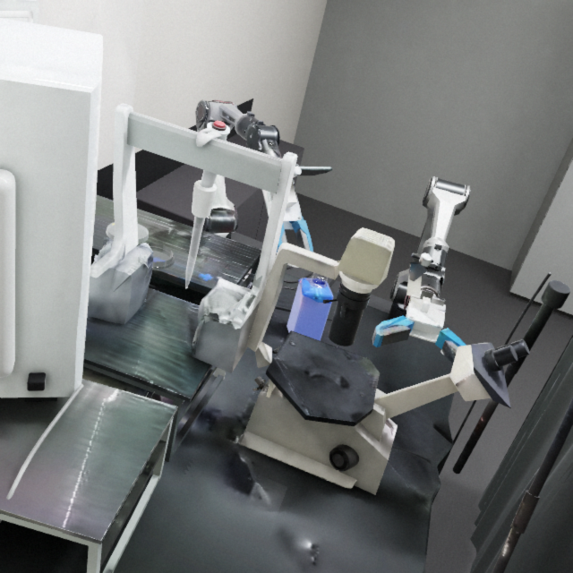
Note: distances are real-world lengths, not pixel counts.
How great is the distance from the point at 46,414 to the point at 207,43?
1.77 m

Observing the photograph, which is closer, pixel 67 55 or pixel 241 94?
pixel 67 55

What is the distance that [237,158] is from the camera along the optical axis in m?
0.91

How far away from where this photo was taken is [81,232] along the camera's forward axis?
2.396 ft

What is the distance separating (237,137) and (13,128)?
7.625 feet

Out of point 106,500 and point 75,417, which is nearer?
point 106,500

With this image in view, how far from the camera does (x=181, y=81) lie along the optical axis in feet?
7.05

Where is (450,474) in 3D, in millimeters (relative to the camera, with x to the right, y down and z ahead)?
(613, 700, 2252)

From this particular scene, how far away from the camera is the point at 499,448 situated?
2.45m

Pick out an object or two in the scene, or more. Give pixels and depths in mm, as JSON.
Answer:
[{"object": "microscope", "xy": [314, 433], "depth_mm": 1075}, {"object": "white pipette", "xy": [206, 190], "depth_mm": 988}]

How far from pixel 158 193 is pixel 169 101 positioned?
0.33 metres

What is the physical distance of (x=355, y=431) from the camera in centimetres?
104.0

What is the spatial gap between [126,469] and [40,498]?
11.3 centimetres

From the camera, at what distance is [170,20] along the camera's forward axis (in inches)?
75.50

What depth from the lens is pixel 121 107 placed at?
91.6 cm

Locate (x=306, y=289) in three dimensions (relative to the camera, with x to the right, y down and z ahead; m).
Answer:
(0.046, 0.007, 1.386)

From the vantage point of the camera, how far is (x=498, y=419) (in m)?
2.61

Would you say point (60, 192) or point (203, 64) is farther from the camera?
point (203, 64)
